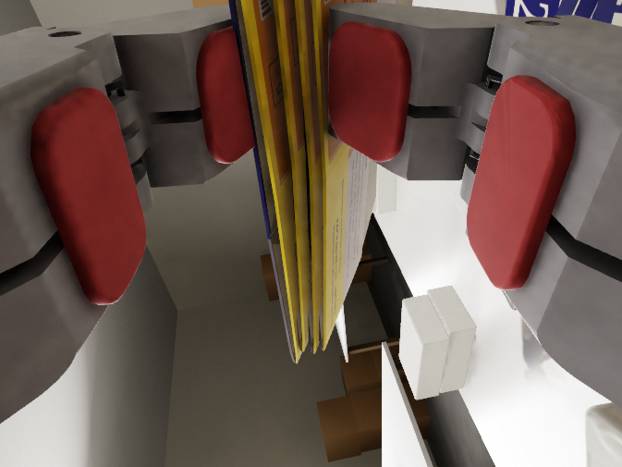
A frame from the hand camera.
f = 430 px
From the viewpoint of this photo, the spot at pixel 476,394 is 92.5 cm away.
Of the two, the spot at pixel 394,222 and the spot at pixel 311,149, the one nearest the camera is the spot at pixel 311,149.
The spot at pixel 428,225 is farther from the camera than the spot at pixel 152,41 by 93.4 cm.
In the real scene, the spot at pixel 564,136 and the spot at pixel 428,225 are separated by 99.9 cm, point to point.
From the lens, the spot at pixel 564,136 is about 5.3 cm away.
From the lens, the spot at pixel 618,153 is about 4.7 cm away.
The distance separating the spot at pixel 476,394 and the spot at pixel 618,153 is roughly 99.9 cm.
